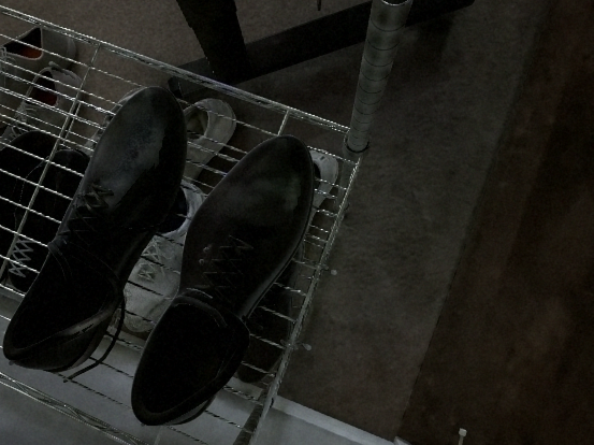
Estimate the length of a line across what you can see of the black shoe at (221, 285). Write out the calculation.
True size ≈ 29.4 cm
Endpoints: (159, 425), (289, 134)
Apparent size = √((289 − 159)² + (425 − 134)²) = 319 px
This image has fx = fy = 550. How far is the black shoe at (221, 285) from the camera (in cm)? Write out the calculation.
Depth = focal length × true size / apparent size = 550 × 29.4 / 319 = 50.7 cm
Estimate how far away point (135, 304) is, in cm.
97.7
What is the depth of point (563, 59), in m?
1.149
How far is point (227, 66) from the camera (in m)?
1.117
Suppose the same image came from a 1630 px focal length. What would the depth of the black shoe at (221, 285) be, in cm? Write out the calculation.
Depth = focal length × true size / apparent size = 1630 × 29.4 / 319 = 150.2 cm
